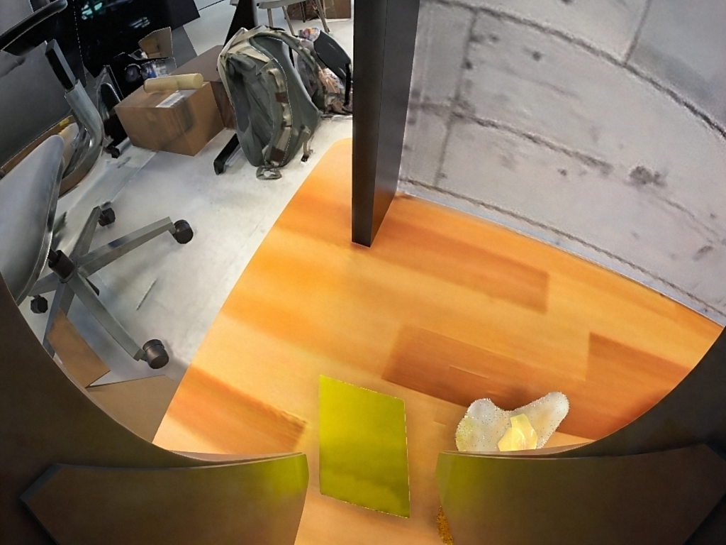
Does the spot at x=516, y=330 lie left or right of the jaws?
right
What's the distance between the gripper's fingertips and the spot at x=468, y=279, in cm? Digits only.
10.9
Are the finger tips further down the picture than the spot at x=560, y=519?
no
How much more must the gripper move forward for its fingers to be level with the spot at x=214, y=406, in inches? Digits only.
1.5
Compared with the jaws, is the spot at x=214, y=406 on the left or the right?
left
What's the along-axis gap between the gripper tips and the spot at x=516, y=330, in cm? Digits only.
6.6
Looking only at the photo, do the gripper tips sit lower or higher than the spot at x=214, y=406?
lower
